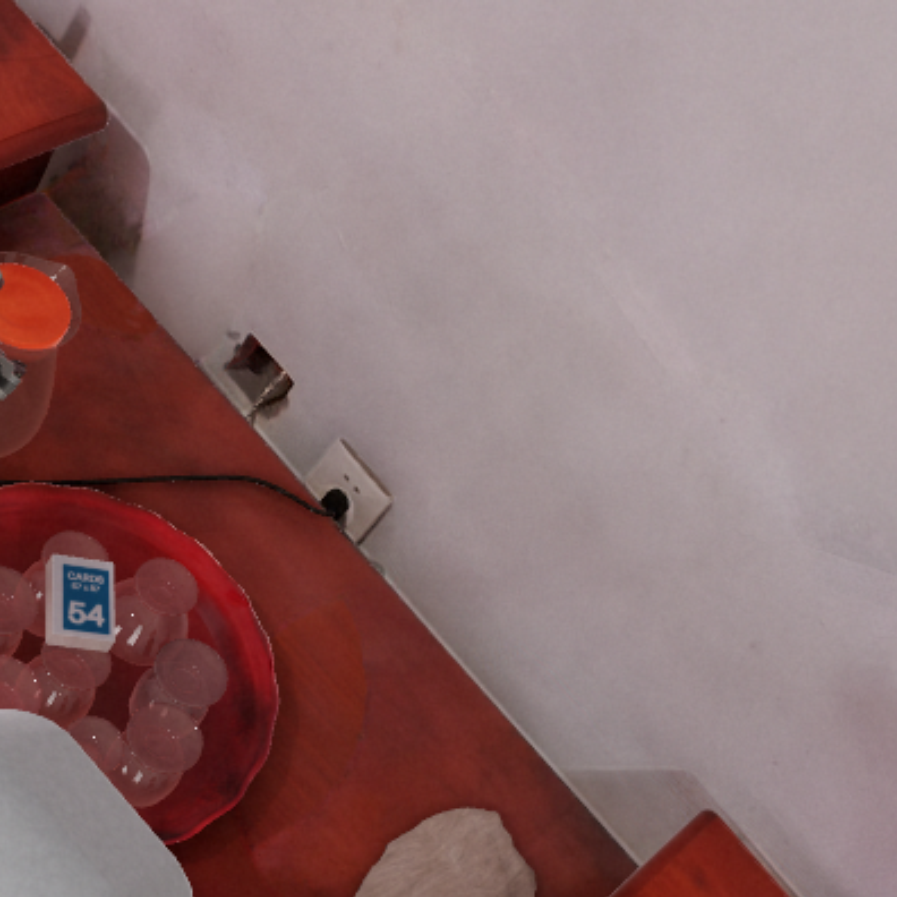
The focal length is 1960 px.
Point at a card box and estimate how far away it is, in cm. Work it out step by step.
Pixel: (87, 590)
Edges: (45, 603), (113, 603)
Apparent size = 113 - 45 = 68 px
Physical size: about 5.6 cm
Depth = focal length * physical size / apparent size = 1960 * 5.6 / 68 = 161.4 cm
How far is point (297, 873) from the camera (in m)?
1.745
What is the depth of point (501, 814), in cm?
188.5
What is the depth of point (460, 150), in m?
1.764
